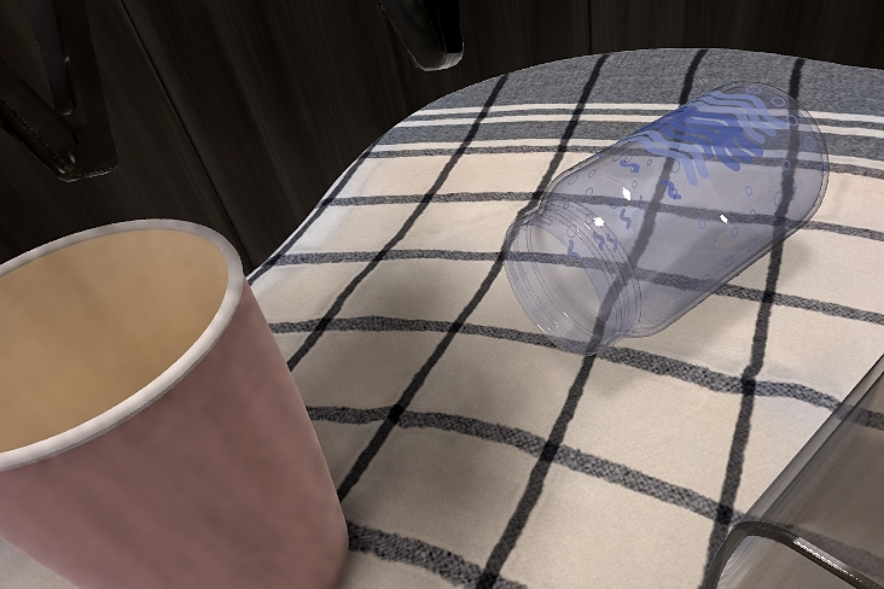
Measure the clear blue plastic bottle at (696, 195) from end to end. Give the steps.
True span ≈ 13.0 cm
Edges: (524, 310), (812, 118)
Span in the image = √((812 - 524)² + (310 - 118)²) = 346 px
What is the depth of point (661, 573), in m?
0.19
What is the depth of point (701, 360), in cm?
24.6
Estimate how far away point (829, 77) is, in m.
0.39
